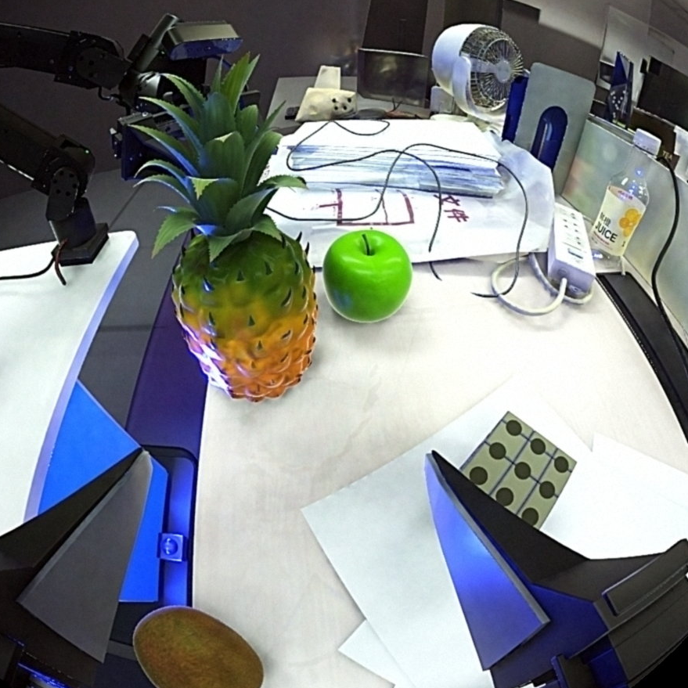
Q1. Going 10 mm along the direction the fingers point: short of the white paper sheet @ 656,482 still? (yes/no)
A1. Yes

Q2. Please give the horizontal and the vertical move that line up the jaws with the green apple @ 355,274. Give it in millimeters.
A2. 44 right and 15 up

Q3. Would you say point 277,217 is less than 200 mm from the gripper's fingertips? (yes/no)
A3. No

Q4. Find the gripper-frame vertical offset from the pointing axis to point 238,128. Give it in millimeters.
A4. 115 up

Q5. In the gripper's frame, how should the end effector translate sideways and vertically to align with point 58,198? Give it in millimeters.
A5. 291 left and 92 up

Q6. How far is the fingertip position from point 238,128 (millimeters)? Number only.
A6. 163

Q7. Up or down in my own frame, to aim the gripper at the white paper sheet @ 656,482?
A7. down

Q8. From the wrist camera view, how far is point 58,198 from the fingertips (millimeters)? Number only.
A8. 407

